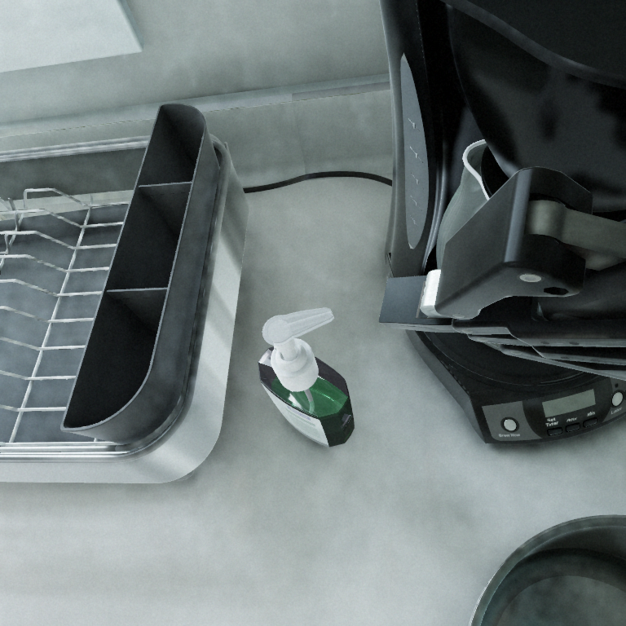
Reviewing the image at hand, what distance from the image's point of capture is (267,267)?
19.98 inches

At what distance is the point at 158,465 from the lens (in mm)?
325

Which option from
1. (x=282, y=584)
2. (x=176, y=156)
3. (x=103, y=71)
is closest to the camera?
(x=282, y=584)

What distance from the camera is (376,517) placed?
1.223ft

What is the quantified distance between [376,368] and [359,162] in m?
0.262

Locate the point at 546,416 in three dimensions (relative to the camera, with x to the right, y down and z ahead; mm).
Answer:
(184, 81, 364)

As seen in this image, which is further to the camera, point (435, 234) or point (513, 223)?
point (435, 234)

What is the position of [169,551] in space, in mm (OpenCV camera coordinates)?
(-119, 198, 383)

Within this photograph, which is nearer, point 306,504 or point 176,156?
point 306,504

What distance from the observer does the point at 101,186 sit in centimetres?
52.0

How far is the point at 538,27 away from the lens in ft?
0.553

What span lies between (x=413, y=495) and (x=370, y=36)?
422mm

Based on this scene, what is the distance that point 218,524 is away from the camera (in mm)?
387

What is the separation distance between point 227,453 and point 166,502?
2.56 inches

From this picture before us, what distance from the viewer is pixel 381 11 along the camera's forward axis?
0.228 meters

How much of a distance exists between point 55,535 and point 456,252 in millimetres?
427

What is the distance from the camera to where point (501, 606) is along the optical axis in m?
0.329
